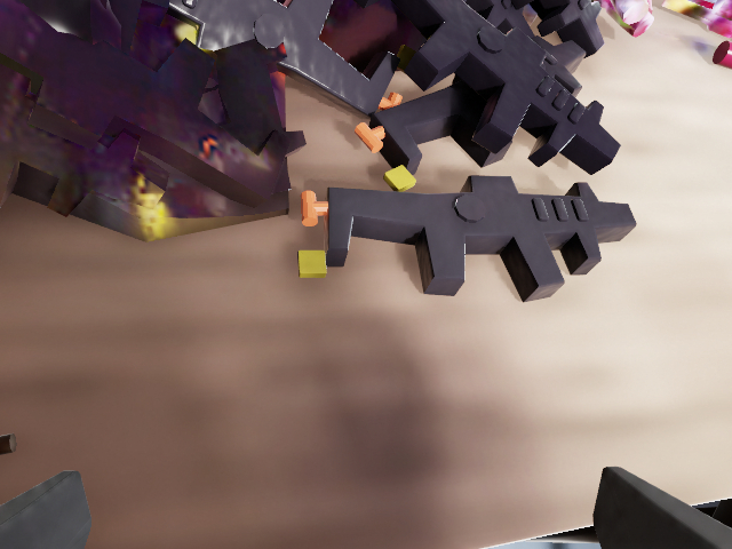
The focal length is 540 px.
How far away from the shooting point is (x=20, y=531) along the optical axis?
8.2cm

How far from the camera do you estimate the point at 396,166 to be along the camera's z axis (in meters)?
0.185

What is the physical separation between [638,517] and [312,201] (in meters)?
0.112

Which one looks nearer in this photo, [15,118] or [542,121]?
[15,118]

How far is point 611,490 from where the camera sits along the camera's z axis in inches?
3.97

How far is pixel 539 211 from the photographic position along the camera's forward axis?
0.174 metres

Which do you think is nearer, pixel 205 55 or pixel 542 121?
pixel 205 55

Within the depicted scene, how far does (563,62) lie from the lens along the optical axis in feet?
0.711

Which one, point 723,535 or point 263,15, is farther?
point 263,15

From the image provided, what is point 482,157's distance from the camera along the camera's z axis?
192mm

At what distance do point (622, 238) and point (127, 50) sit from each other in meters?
0.165

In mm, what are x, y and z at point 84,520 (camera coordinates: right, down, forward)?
(-54, 47, 102)

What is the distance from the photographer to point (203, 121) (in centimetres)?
14.9

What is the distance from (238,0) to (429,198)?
8.3cm

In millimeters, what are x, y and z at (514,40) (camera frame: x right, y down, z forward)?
(50, -80, 185)

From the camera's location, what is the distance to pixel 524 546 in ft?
2.734

